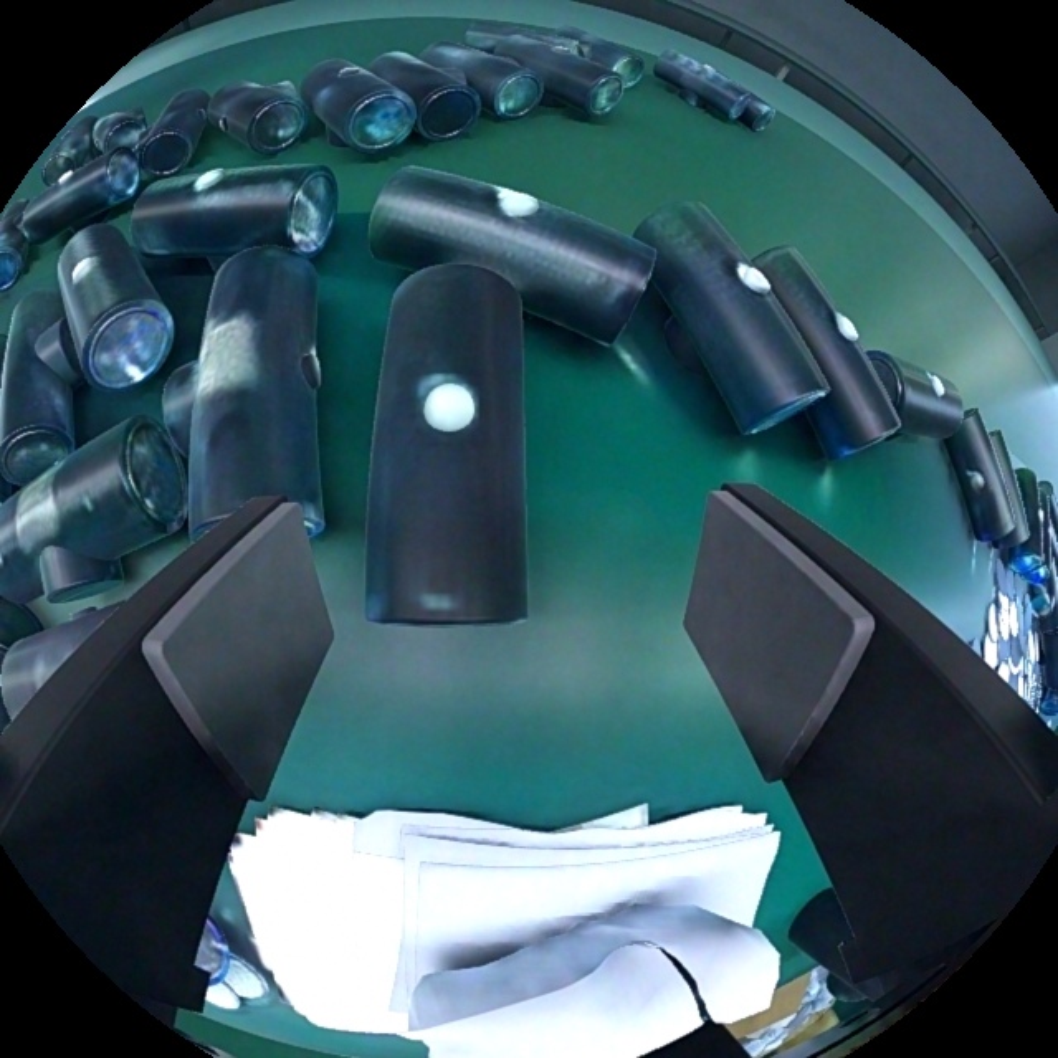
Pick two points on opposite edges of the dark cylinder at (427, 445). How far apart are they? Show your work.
True size ≈ 4.3 cm
Edge pixels: (372, 445), (525, 445)
Size in the image = 525 − 372 = 153 px
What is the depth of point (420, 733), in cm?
13.9
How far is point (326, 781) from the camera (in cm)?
12.9
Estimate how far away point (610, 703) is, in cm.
15.4
